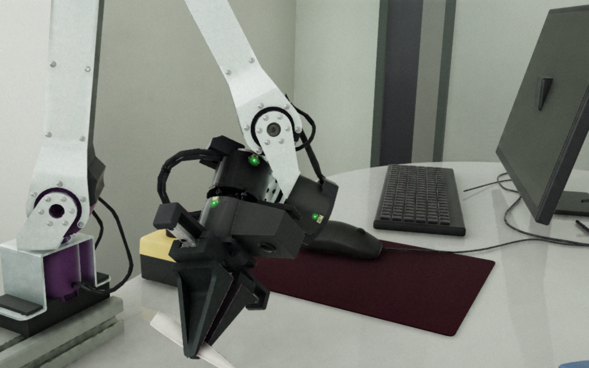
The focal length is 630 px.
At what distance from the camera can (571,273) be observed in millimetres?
880

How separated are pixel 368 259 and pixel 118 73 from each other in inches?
54.03

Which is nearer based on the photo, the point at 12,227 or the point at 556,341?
the point at 556,341

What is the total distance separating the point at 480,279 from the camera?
0.842m

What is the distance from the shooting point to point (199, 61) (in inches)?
93.26

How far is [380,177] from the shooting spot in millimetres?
1402

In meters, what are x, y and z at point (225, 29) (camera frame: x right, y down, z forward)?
(-0.064, -0.144, 0.582)

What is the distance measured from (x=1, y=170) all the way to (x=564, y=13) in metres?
1.732

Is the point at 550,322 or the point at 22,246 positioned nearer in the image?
the point at 22,246

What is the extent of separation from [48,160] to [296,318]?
0.325m

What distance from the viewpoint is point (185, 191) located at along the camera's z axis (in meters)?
2.405

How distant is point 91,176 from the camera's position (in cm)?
58.4

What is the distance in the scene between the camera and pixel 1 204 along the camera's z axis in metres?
2.092

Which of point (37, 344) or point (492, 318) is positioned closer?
point (37, 344)

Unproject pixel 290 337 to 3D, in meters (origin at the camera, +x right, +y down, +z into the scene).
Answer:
(-0.004, 0.167, 0.679)

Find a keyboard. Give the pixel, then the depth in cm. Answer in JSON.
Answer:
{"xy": [408, 191], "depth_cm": 120.4}

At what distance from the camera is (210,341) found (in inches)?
21.46

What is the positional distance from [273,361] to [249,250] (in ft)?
0.419
